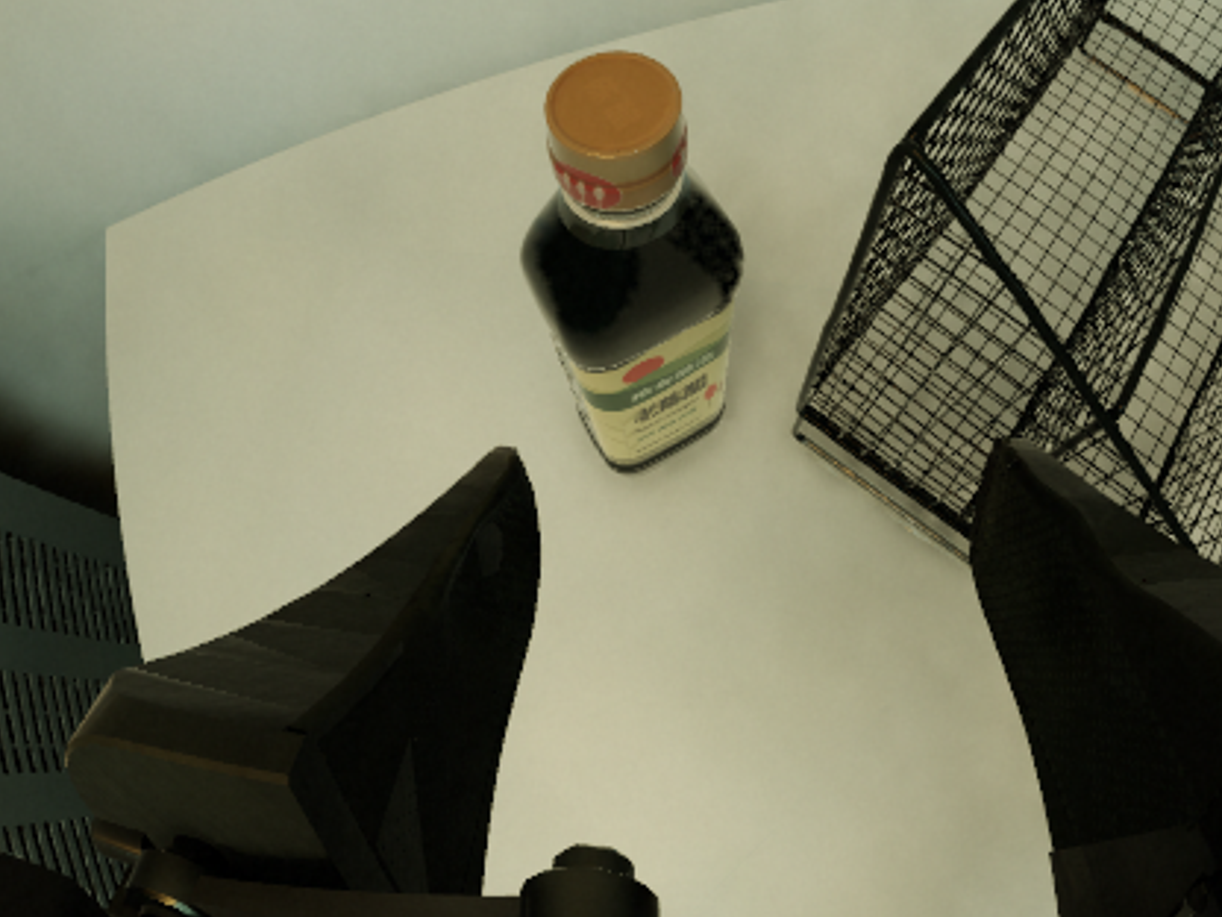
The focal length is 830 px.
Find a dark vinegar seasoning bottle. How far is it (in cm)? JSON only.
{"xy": [621, 142], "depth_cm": 17.8}
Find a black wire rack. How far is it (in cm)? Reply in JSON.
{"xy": [1003, 33], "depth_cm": 20.1}
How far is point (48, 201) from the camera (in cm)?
39.2
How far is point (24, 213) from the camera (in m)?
0.388
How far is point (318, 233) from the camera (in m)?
0.440
